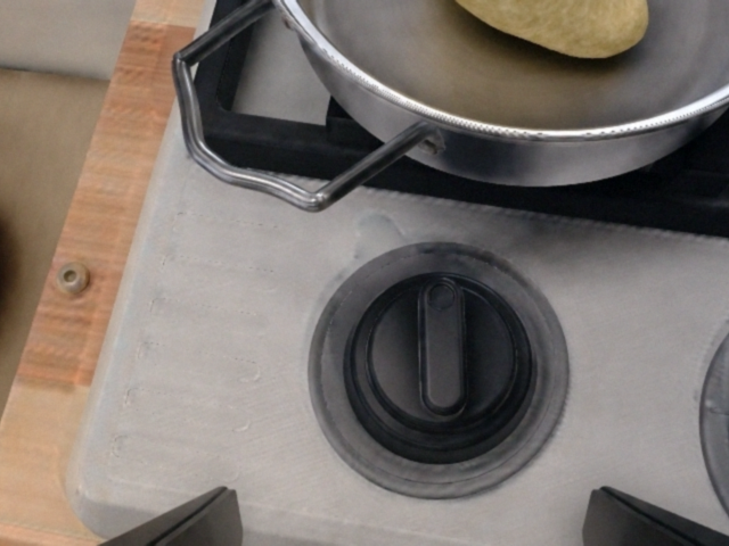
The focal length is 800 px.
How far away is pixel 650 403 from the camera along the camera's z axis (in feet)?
0.484

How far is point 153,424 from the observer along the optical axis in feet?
0.499

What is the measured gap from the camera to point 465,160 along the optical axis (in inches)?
5.04

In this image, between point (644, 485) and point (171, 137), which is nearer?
point (644, 485)

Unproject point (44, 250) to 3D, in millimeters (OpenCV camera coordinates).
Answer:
(-110, -8, 278)

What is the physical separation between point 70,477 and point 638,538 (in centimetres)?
10.6

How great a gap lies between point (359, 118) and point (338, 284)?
3.7 centimetres

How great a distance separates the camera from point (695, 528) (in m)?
0.089

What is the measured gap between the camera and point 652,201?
148 millimetres

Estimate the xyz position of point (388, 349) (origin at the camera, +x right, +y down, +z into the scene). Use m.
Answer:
(0.004, 0.013, 0.139)

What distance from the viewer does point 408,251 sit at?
0.517ft

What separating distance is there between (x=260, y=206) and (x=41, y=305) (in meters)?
0.053

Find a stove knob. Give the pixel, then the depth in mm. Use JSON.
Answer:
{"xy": [416, 342], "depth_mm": 139}

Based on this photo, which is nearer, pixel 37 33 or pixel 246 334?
pixel 246 334

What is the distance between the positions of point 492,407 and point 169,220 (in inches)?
3.01

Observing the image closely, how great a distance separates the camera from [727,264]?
0.155 metres

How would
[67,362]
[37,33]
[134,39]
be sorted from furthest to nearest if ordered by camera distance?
[37,33]
[134,39]
[67,362]

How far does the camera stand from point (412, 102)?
11.6 centimetres
